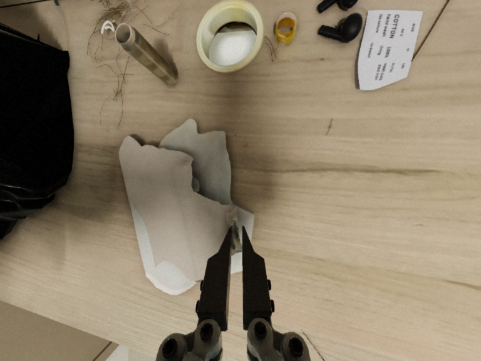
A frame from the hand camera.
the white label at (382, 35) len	7 centimetres
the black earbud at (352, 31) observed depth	13 centimetres
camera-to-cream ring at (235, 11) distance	17 centimetres
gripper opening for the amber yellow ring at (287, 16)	2 centimetres
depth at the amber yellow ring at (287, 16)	14 centimetres
